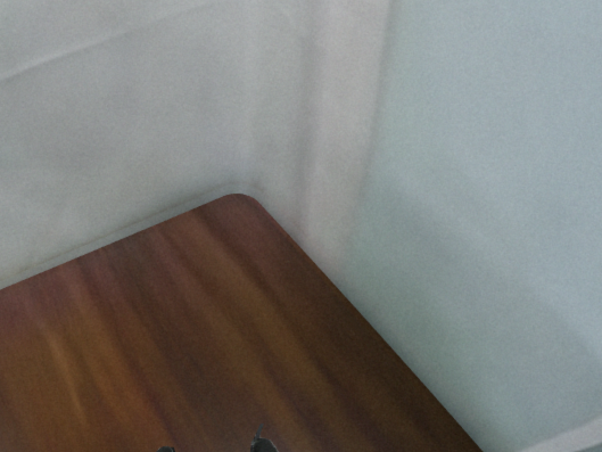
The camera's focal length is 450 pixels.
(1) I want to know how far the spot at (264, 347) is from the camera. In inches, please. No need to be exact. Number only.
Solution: 12
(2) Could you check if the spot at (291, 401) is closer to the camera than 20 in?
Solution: yes
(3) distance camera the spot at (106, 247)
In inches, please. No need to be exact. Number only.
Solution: 14
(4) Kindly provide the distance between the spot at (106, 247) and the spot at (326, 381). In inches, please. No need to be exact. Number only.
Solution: 8
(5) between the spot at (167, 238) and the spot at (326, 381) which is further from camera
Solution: spot at (167, 238)
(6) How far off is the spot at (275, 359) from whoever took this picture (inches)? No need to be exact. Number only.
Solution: 12
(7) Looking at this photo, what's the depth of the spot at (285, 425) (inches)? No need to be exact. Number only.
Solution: 11
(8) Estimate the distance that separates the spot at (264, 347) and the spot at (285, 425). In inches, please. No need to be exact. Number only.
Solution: 2
